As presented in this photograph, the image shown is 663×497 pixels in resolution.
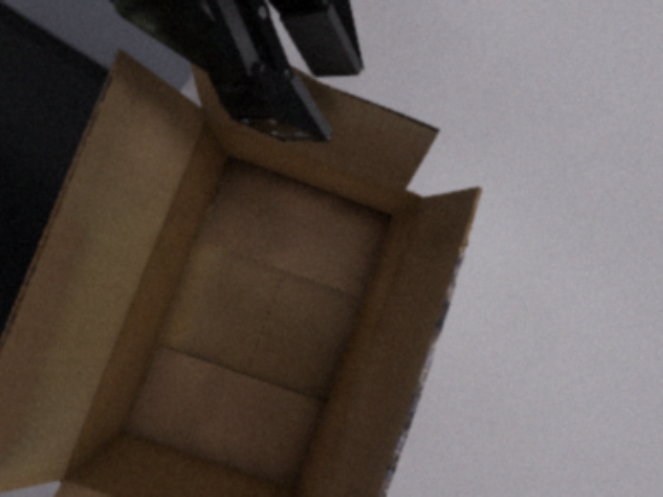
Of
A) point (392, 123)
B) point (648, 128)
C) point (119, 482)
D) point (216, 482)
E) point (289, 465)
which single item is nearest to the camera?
point (392, 123)

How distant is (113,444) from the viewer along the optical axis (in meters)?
0.376

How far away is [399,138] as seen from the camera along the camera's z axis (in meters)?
0.274

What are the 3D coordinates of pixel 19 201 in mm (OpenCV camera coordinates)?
(-538, -82, 977)

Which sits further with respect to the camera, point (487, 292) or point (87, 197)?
point (487, 292)

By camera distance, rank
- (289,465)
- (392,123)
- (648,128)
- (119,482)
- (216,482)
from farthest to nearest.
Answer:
1. (648,128)
2. (289,465)
3. (216,482)
4. (119,482)
5. (392,123)

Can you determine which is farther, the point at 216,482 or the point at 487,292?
the point at 487,292

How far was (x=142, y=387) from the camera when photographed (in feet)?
1.346

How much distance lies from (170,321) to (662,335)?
0.388 meters

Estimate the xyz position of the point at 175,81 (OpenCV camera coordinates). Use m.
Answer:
(-0.347, -0.373, 1.240)

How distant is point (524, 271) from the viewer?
426 mm

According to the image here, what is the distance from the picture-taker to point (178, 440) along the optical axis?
406 millimetres

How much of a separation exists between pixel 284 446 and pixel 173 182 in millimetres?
213

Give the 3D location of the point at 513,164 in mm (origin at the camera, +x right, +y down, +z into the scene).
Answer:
(147, -68, 431)

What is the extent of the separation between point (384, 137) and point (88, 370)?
203mm

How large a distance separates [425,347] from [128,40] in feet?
4.004

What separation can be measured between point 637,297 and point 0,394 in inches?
17.11

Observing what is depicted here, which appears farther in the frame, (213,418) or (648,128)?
(648,128)

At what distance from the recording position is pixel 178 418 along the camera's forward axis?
1.335 ft

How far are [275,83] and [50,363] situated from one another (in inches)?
7.16

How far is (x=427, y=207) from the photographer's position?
30.9 cm

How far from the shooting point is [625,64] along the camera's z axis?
43.8 centimetres

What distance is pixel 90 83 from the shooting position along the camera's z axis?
993mm
